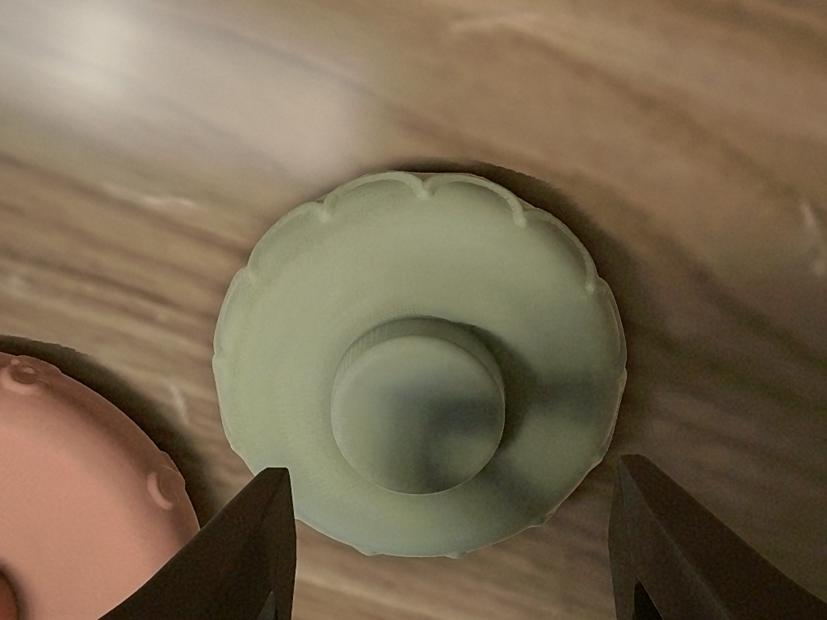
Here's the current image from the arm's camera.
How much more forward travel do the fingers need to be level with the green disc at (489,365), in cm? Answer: Approx. 2.8 centimeters
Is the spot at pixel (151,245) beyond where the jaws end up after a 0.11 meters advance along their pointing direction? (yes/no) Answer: No
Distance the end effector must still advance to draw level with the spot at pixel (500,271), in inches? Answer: Approx. 1.4 inches
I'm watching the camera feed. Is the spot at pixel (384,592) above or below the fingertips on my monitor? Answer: Below
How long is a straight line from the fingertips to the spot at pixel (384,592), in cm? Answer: Approx. 7.1 centimeters
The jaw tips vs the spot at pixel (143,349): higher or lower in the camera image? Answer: Lower
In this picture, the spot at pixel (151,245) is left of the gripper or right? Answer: Left
